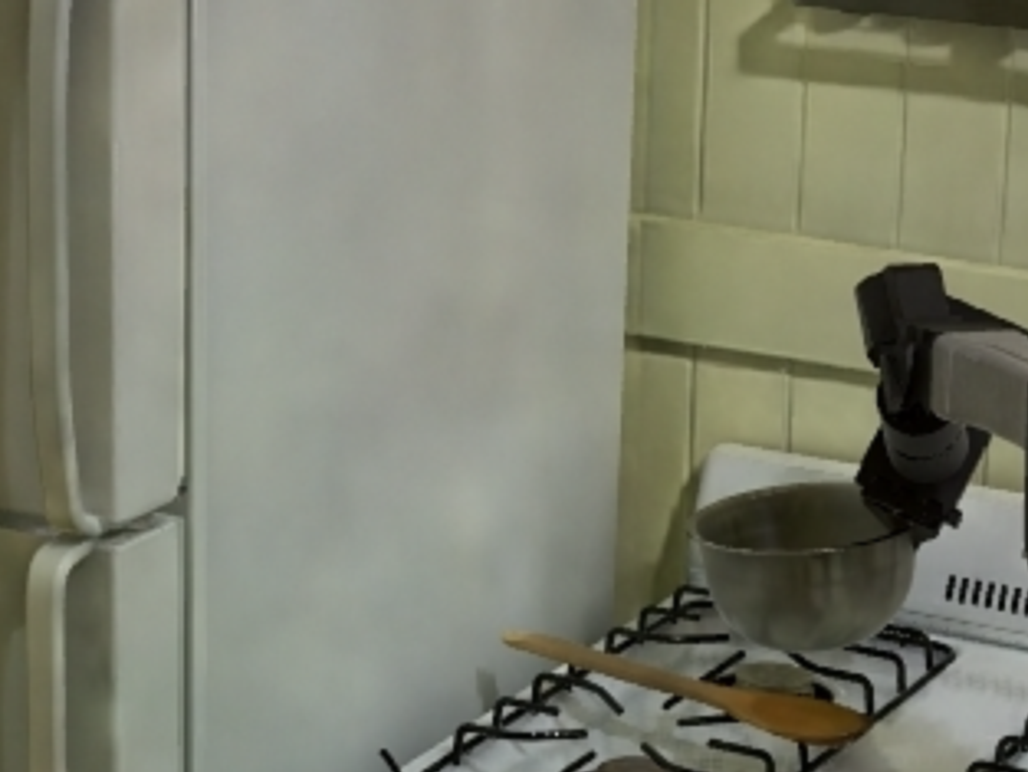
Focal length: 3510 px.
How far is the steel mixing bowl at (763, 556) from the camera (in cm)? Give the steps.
Real size ≈ 14.9 cm
Edge pixels: (710, 591), (909, 541)
Apparent size = √((909 - 710)² + (591 - 541)²) = 205 px
Distance = focal length · real size / apparent size = 3510 · 14.9 / 205 = 255.1 cm
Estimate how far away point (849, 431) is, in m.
2.798
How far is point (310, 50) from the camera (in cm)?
222.7
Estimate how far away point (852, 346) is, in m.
2.754
